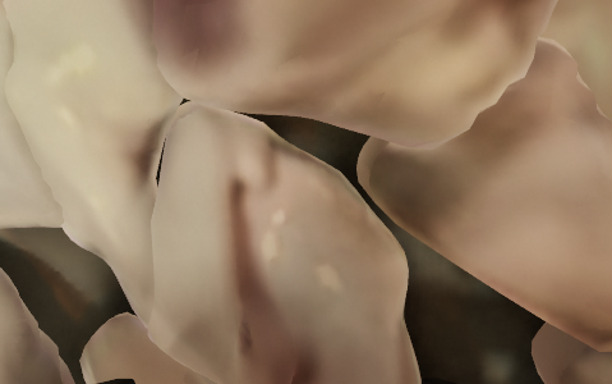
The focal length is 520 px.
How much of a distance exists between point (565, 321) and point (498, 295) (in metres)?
0.037

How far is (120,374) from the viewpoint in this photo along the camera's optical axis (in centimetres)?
9.2

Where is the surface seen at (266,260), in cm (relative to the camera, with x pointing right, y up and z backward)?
(-0.7, -1.1, -8.5)

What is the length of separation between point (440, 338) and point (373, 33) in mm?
62

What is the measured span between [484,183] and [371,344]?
0.117 ft

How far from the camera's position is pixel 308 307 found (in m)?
0.081

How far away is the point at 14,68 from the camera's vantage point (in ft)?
0.283

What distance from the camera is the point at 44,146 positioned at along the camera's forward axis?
0.295 ft

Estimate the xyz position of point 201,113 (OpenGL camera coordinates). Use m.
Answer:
(-0.018, 0.013, -0.089)

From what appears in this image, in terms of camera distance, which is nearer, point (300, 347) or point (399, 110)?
point (399, 110)

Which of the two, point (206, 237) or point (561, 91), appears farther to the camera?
point (206, 237)

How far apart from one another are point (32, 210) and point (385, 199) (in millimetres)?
66

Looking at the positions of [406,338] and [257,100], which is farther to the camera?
[406,338]

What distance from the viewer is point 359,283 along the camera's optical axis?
8.2 centimetres

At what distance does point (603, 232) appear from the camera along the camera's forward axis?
54mm

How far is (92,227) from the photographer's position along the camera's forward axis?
0.091m

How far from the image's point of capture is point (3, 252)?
0.409 feet

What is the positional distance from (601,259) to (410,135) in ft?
0.080

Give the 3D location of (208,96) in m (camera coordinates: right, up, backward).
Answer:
(-0.012, 0.011, -0.062)

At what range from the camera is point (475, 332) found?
92mm
